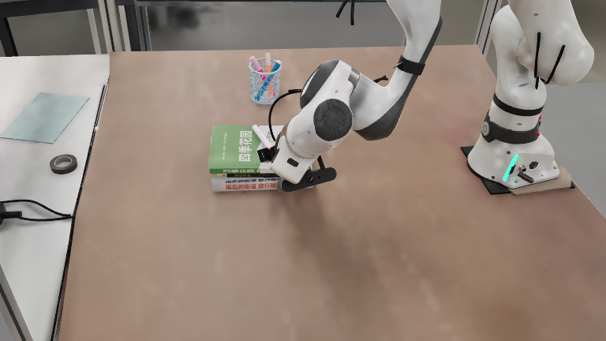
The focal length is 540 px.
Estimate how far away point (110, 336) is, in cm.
94.6
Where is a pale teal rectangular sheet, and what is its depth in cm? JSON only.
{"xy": [50, 124], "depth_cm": 141.9}
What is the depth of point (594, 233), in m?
1.22
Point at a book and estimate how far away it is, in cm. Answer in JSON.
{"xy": [232, 180], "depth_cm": 123.8}
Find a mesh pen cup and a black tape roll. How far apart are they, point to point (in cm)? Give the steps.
Mesh pen cup: pixel (264, 101), depth ≈ 156.7 cm
Black tape roll: pixel (54, 166), depth ≈ 127.4 cm
Offset across the image ≈ 50.7 cm
Depth offset = 156.7 - 127.4 = 29.3 cm
Straight-line distance = √(offset across the image² + depth offset²) = √(50.7² + 29.3²) = 58.6 cm
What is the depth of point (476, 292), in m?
1.07
